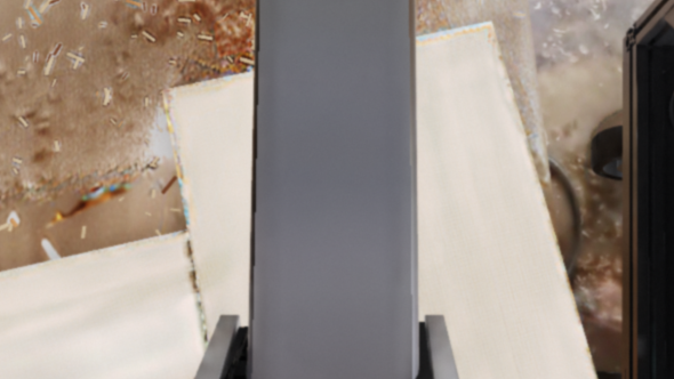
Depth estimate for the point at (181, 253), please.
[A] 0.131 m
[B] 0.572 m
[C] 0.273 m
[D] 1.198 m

C

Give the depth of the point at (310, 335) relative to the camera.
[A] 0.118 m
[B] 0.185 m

A

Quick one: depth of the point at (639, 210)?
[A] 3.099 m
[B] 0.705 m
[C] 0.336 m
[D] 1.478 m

B

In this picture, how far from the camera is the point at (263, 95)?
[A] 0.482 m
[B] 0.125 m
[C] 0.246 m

B

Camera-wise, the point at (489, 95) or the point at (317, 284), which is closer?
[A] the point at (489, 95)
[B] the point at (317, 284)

B

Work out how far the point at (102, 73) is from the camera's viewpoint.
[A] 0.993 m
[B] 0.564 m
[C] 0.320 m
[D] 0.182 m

C

